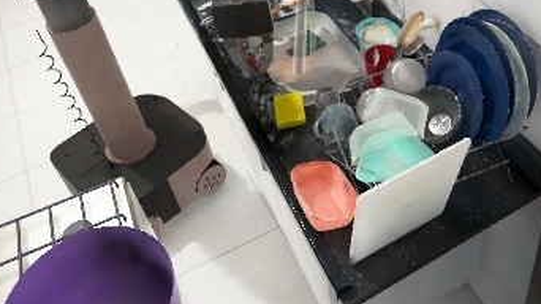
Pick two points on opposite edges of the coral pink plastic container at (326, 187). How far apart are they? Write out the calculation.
Actual span: about 12.3 cm
Edge pixels: (300, 205), (349, 181)
Span in the image = sqrt((349 - 300)^2 + (205 - 181)^2) = 55 px
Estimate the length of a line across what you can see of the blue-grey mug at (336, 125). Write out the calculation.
Actual span: about 8.9 cm
Edge pixels: (324, 138), (352, 110)
Span in the image = sqrt((352 - 324)^2 + (138 - 110)^2) = 40 px
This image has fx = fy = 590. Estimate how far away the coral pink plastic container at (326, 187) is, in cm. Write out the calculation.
Distance = focal length * actual span / span in the image = 590 * 12.3 / 55 = 131.9 cm
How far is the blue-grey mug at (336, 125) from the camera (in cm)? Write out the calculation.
Distance = focal length * actual span / span in the image = 590 * 8.9 / 40 = 131.3 cm
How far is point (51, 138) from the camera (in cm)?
269.4
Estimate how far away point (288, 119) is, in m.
1.493
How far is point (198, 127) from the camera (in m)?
2.258
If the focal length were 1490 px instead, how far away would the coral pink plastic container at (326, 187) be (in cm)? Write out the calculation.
Distance = focal length * actual span / span in the image = 1490 * 12.3 / 55 = 333.2 cm
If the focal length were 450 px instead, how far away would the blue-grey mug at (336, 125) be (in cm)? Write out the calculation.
Distance = focal length * actual span / span in the image = 450 * 8.9 / 40 = 100.1 cm
